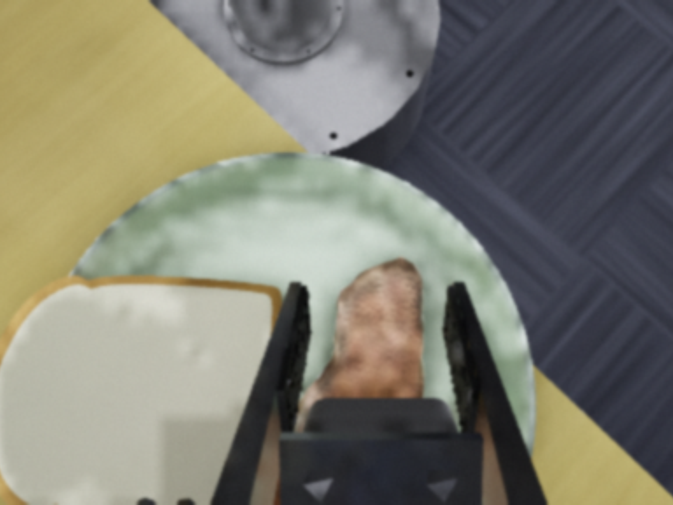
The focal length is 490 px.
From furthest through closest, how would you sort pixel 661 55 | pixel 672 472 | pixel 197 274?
pixel 661 55 → pixel 672 472 → pixel 197 274

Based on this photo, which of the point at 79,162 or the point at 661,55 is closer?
the point at 79,162

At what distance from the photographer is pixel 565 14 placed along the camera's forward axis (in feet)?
3.481

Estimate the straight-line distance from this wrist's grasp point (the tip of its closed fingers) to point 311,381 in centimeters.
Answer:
7.1

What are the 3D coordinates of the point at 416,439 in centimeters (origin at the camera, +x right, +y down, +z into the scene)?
(1.1, 2.5, 6.4)

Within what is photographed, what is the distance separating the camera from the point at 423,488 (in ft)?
0.211

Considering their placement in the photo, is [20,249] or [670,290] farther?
[670,290]

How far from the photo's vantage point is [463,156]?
3.350 ft

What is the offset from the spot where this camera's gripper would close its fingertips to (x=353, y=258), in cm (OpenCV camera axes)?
(-0.7, -1.8, 6.0)

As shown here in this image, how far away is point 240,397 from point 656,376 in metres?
0.987

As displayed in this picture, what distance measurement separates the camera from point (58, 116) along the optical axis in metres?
0.271

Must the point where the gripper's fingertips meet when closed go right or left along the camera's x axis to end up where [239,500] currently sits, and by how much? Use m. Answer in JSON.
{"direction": "left", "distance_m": 0.036}

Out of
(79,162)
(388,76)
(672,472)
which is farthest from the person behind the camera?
(672,472)

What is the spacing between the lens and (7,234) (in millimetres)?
261

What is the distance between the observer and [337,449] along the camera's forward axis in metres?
0.065

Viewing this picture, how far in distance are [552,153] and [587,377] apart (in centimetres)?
46.7

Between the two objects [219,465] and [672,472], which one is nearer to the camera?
[219,465]

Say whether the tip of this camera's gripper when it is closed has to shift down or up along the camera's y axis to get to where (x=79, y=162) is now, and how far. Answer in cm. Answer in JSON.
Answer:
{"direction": "up", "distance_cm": 6.8}

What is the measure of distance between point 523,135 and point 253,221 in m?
0.923

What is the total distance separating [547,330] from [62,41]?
920 mm

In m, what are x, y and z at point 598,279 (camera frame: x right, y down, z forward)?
(0.535, 0.055, 0.955)

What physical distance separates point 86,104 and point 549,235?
2.991ft

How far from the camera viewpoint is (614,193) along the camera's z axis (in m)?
0.983

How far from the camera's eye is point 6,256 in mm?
259

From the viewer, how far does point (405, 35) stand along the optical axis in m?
0.787

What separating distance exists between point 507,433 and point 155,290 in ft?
0.516

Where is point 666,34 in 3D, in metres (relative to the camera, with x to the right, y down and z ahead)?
(0.739, -0.488, 1.036)
